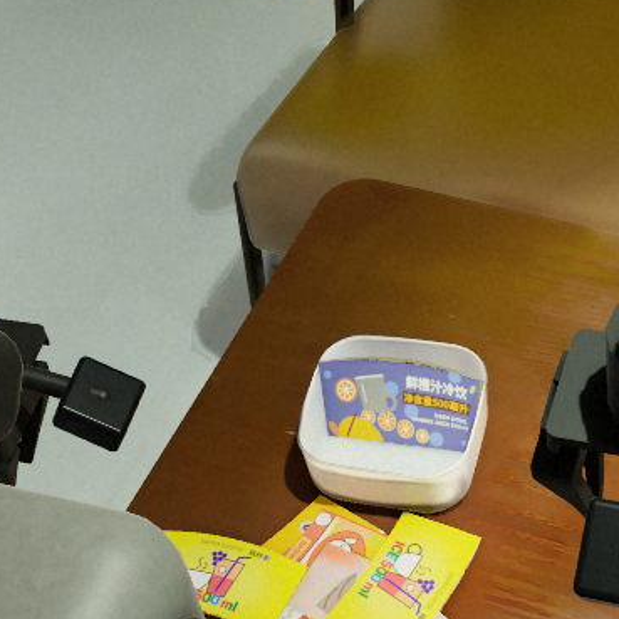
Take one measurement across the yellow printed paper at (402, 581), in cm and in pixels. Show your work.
True span ~ 6.0 cm
Opposite edges: (372, 559), (440, 609)
Span in the image = sqrt((440 - 372)**2 + (609 - 559)**2) = 84 px
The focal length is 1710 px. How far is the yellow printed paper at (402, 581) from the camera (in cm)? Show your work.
Distance from the camera = focal length * true span / span in the image = 1710 * 6.0 / 84 = 122.1 cm
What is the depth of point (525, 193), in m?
1.69
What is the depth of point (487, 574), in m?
1.18
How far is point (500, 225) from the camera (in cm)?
139.8
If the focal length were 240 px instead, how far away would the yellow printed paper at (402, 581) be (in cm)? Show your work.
Distance from the camera = focal length * true span / span in the image = 240 * 6.0 / 84 = 17.1 cm
